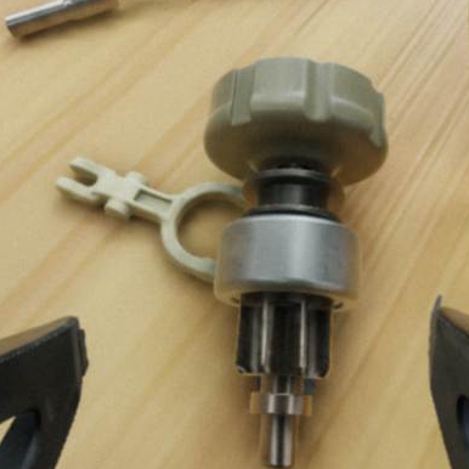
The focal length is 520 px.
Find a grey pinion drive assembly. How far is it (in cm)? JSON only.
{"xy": [309, 250], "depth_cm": 13.5}
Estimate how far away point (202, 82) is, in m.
0.228
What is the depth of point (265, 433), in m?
0.134
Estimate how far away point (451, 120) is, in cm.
21.7
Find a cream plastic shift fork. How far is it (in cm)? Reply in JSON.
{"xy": [112, 188], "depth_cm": 18.6}
